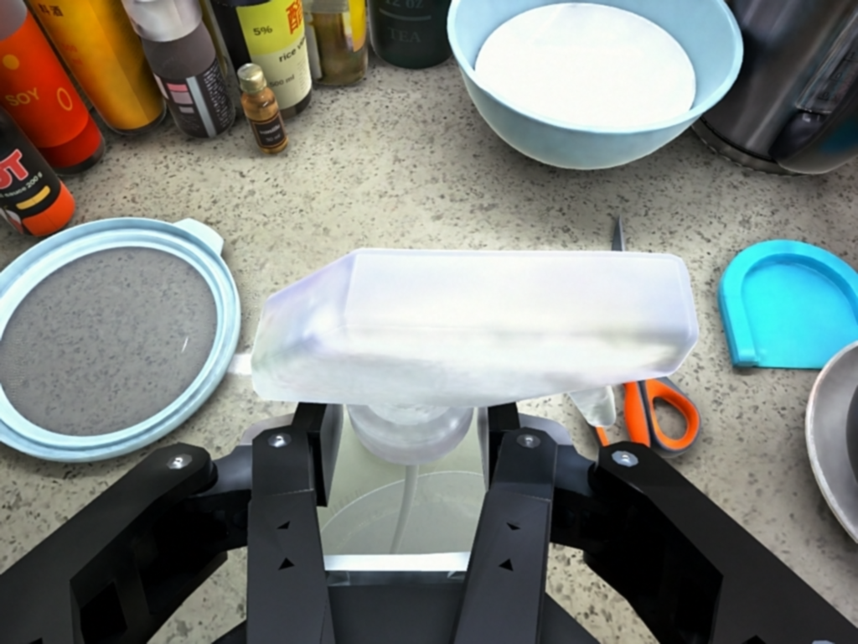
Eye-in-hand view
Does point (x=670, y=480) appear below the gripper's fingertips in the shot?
yes
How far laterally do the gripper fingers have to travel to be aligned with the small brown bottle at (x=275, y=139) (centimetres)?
12.2 centimetres left
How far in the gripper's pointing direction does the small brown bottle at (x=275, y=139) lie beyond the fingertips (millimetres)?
383 millimetres
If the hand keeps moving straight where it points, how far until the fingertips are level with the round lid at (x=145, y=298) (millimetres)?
275 millimetres
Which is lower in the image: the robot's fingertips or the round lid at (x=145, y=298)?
the robot's fingertips
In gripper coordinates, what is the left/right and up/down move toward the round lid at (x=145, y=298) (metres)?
0.204 metres left, 0.084 metres down
